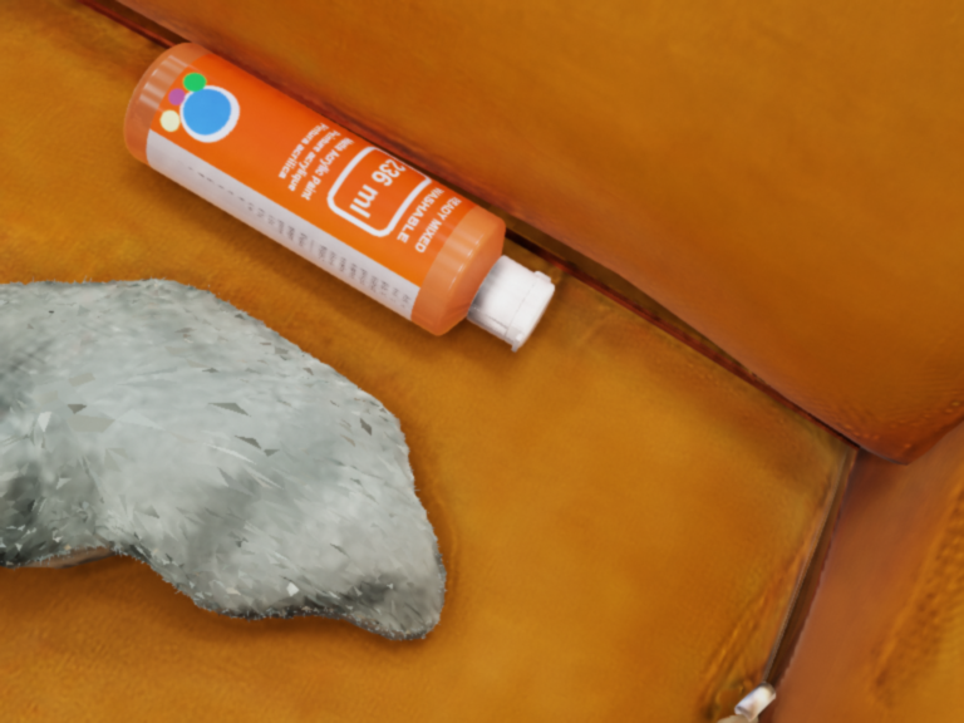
Prompt: Figure out the length of the orange bottle at pixel [418, 278]. Answer in millimeters.
Response: approx. 141 mm

Prompt: the orange bottle at pixel [418, 278], width
Answer in millimeters.
Response: approx. 47 mm

Prompt: How far away does the orange bottle at pixel [418, 278] sit from the point where this was shot? Answer in millimeters.
Response: approx. 435 mm

